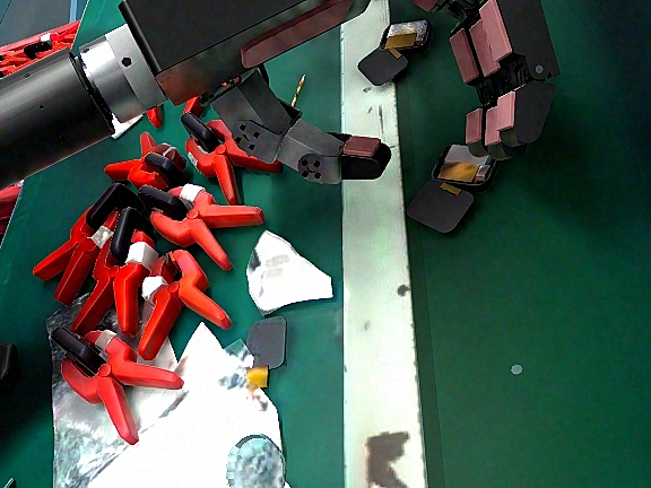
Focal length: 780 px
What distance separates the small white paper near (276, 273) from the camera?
Roughly 51.8 cm from the viewpoint.

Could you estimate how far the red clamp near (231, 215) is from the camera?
About 55.3 cm.

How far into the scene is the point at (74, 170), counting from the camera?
Maybe 69.4 cm.

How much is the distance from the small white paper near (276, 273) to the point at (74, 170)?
27.4 cm

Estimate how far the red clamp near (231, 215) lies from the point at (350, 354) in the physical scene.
Estimated: 14.9 cm.

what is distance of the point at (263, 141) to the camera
The camera is 49.4 cm from the point at (263, 141).

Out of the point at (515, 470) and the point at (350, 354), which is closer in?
The nearer one is the point at (515, 470).

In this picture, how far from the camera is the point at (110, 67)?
I'd say 39.7 cm.

